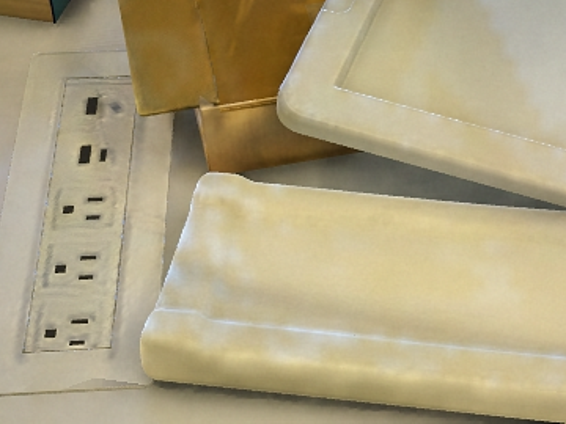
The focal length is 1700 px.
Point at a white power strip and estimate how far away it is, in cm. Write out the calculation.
Position in the image: (68, 247)
Endpoints: (0, 219), (164, 233)
Apparent size = sqrt((164 - 0)^2 + (233 - 219)^2) = 165 px
Actual size: about 7.9 cm
Distance = focal length * actual size / apparent size = 1700 * 7.9 / 165 = 81.4 cm
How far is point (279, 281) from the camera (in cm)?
74.6
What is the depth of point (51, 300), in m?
0.759
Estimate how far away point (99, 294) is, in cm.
76.3
